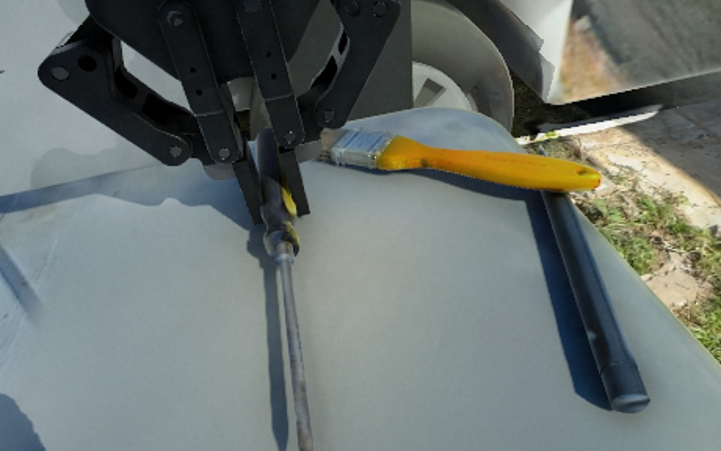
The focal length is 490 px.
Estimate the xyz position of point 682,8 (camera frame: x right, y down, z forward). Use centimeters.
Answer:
(62.9, -42.5, 92.7)

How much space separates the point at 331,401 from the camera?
0.175m

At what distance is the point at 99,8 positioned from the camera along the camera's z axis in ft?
0.519

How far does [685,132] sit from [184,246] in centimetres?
165.1

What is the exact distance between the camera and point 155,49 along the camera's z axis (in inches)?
6.69

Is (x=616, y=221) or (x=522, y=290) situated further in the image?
(x=616, y=221)

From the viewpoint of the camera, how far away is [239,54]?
0.177 metres

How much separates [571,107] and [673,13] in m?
0.690

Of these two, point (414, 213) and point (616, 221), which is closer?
point (414, 213)

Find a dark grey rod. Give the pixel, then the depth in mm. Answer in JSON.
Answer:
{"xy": [615, 345], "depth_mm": 162}

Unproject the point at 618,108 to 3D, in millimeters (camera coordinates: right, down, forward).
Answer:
(848, -386, 1583)

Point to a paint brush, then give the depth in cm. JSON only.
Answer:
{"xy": [395, 149], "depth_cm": 25.8}

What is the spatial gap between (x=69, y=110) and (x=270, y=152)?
77.3 cm

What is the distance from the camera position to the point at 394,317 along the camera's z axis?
0.197 meters

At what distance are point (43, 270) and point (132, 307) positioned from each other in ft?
0.210

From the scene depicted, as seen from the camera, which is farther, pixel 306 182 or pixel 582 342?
pixel 306 182

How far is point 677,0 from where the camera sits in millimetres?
914

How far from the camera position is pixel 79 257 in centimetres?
24.6

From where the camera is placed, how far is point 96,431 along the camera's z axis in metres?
0.176
